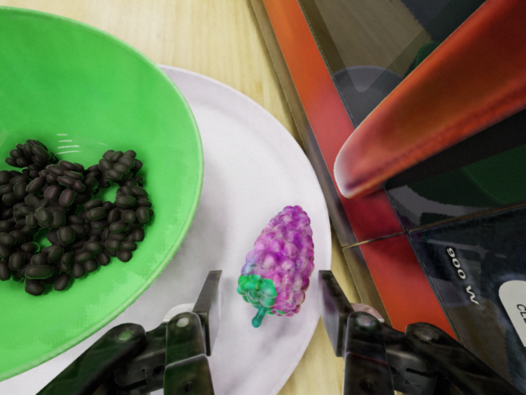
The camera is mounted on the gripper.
Q1. How far in the gripper's pointing direction does the spot at (313, 298) lie beyond the fingertips?
A1. 0.7 inches

Q2. The spot at (218, 117) or the spot at (237, 265) — which is the hand nearer to?
A2. the spot at (237, 265)

Q3. In which direction and by how much should the end effector translate sideways to align with the spot at (313, 298)?
A3. right: 1.2 inches

Q4. As viewed from the wrist camera, by how much is the spot at (313, 298) above or below the gripper's line?
A4. down: 0.9 inches

